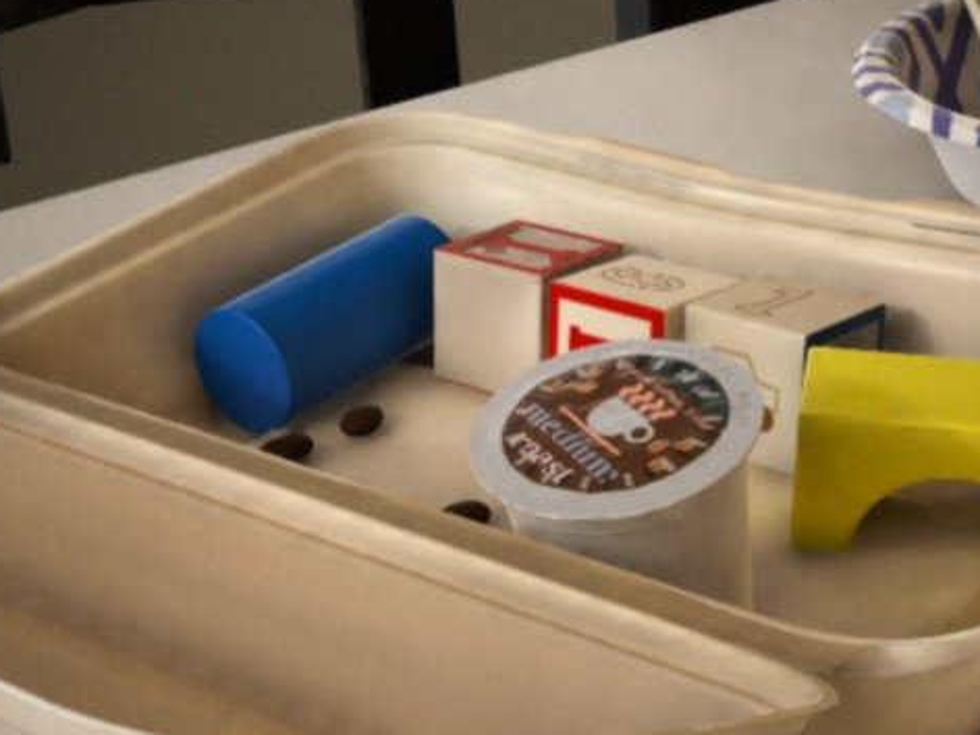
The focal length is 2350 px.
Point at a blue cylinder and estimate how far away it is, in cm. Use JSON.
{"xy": [254, 347], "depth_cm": 49.9}
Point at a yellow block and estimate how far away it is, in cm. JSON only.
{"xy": [949, 412], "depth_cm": 43.2}
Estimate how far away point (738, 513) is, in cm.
40.0
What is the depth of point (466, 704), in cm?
35.3
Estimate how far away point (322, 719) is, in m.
0.36
